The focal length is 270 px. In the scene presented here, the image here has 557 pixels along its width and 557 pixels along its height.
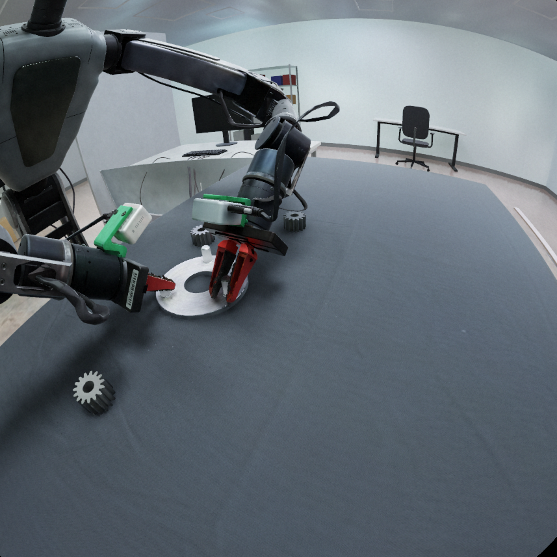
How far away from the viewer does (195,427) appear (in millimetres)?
216

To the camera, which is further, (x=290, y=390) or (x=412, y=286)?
(x=412, y=286)

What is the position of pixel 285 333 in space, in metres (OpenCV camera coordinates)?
(0.008, 0.062, 0.306)

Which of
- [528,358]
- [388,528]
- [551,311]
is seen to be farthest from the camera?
[551,311]

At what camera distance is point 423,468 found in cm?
16.8

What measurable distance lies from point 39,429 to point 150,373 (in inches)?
6.43

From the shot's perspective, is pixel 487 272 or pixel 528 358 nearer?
pixel 528 358

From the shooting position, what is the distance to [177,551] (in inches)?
4.79

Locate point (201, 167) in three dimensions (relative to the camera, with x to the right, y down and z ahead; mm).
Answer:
(-458, -660, 1473)

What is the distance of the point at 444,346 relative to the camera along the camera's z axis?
267 mm

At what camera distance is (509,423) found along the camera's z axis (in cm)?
17.6

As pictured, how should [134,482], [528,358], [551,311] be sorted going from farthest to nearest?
[551,311] > [528,358] > [134,482]

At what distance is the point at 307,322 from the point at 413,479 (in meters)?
0.21

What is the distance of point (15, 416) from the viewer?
189mm

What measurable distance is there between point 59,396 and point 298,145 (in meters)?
0.45

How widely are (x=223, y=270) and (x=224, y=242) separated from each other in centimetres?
3.5

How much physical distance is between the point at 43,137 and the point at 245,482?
0.70 metres

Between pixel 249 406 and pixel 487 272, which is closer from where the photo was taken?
pixel 249 406

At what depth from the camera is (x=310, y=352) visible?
0.28m

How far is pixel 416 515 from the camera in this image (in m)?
0.14

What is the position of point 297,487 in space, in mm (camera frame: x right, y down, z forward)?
(16, 167, 171)

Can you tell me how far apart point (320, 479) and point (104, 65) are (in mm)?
787

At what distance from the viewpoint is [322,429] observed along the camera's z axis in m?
0.21
